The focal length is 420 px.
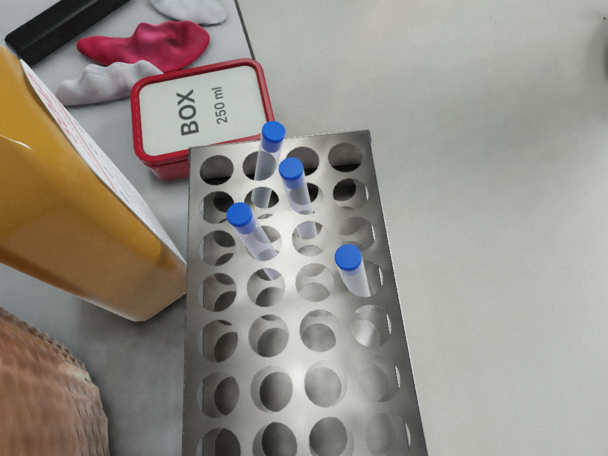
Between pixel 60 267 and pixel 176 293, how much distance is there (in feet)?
0.359

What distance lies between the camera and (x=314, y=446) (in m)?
0.258

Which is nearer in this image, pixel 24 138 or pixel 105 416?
pixel 24 138

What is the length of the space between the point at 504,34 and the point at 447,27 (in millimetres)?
54

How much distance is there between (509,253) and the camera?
1.076ft

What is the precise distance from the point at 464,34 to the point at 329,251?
30.8 centimetres

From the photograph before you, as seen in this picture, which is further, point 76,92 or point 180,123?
point 76,92

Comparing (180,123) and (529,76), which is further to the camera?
(529,76)

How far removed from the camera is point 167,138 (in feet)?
1.077

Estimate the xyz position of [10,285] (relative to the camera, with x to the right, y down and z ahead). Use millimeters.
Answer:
(-223, 44, 323)

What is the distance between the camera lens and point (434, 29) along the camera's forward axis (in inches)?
16.53

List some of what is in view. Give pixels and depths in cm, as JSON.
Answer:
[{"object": "long black bar", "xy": [62, 16], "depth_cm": 40.1}, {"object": "test tube", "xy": [266, 156], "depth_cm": 23.7}]

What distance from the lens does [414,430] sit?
0.195 metres

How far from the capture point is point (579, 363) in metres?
0.296

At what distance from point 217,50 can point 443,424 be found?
370 mm

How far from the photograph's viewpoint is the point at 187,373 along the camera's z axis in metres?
0.209

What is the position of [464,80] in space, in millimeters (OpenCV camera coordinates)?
(149, -137, 394)

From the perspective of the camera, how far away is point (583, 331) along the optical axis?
304 mm
